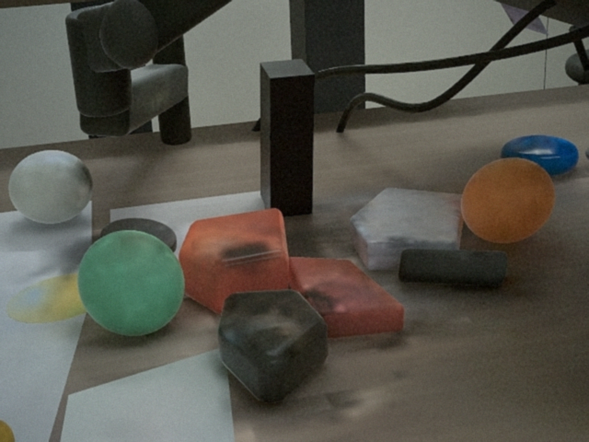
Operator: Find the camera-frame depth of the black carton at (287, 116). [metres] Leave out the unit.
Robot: 0.768
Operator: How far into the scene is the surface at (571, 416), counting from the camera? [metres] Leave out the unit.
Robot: 0.520
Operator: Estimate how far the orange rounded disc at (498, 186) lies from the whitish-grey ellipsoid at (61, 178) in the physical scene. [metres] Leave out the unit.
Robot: 0.359
